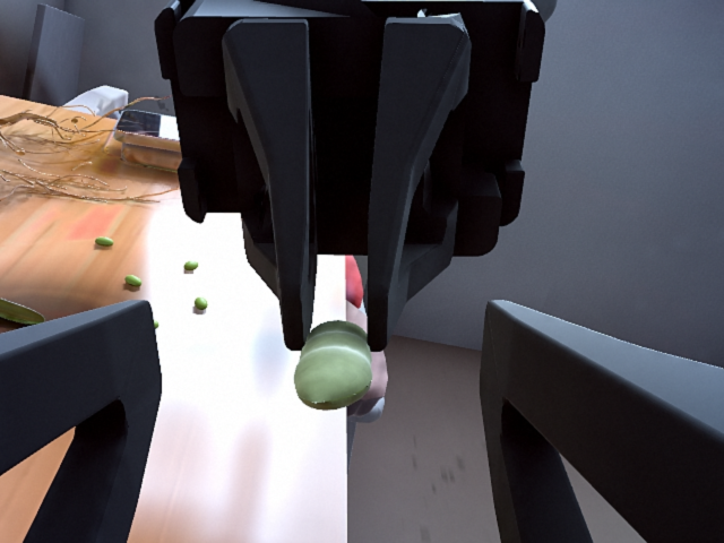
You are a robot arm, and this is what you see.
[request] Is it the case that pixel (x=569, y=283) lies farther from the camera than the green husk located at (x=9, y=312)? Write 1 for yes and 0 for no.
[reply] 1
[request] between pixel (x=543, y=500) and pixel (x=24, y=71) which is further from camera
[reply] Pixel (x=24, y=71).
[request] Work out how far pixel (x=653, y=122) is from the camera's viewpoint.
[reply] 1.72 meters.
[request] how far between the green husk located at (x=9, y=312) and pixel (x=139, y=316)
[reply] 0.30 meters.
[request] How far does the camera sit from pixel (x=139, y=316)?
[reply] 0.09 meters.
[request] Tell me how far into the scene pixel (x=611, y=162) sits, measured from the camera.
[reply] 1.76 meters.
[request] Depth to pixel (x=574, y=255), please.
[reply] 1.87 meters.
